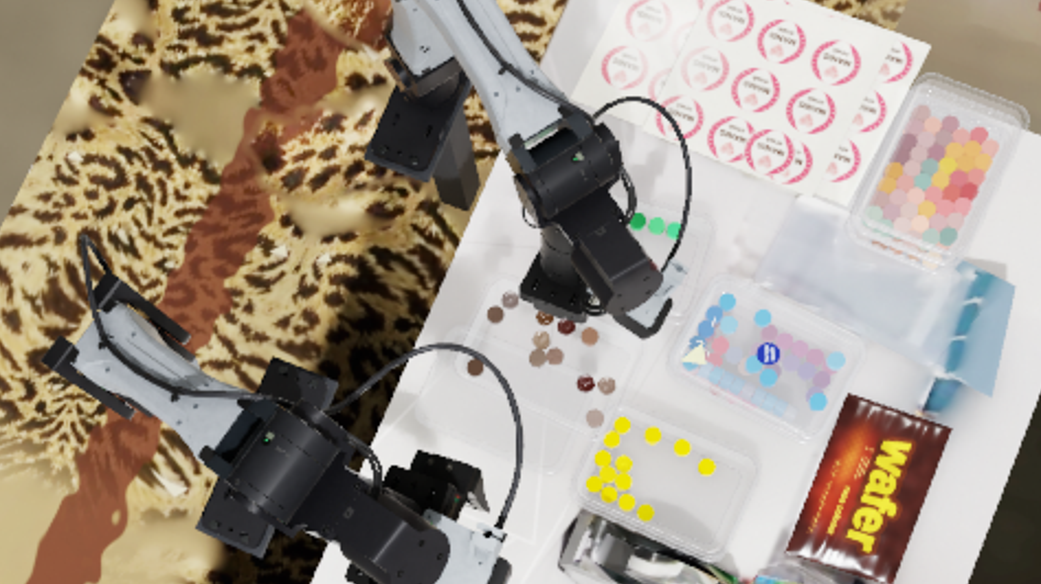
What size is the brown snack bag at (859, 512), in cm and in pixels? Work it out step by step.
Physical size: about 17.6 cm
Edge pixels: (838, 568), (899, 410)
Size in the image = sqrt((899 - 838)^2 + (568 - 410)^2) = 169 px
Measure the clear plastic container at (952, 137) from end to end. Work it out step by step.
Physical size: about 17.5 cm
Edge pixels: (906, 241), (977, 90)
Size in the image = sqrt((977 - 906)^2 + (241 - 90)^2) = 167 px
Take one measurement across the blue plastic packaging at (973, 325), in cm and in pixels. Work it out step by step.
Physical size: about 11.6 cm
Edge pixels: (962, 381), (985, 270)
Size in the image = sqrt((985 - 962)^2 + (381 - 270)^2) = 113 px
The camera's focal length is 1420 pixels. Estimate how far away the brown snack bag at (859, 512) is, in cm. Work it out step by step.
Distance = focal length * physical size / size in the image = 1420 * 17.6 / 169 = 147.9 cm
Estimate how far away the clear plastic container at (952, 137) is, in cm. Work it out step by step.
Distance = focal length * physical size / size in the image = 1420 * 17.5 / 167 = 148.8 cm
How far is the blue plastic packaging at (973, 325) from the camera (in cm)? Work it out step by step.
Distance = focal length * physical size / size in the image = 1420 * 11.6 / 113 = 145.8 cm
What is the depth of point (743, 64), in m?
1.568
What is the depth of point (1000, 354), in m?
1.435
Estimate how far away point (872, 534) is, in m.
1.445
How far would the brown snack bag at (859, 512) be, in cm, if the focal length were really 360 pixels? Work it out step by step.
Distance = focal length * physical size / size in the image = 360 * 17.6 / 169 = 37.5 cm
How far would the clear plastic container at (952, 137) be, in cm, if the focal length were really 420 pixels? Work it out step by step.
Distance = focal length * physical size / size in the image = 420 * 17.5 / 167 = 44.0 cm
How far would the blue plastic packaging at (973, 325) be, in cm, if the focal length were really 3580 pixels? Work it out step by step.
Distance = focal length * physical size / size in the image = 3580 * 11.6 / 113 = 367.5 cm
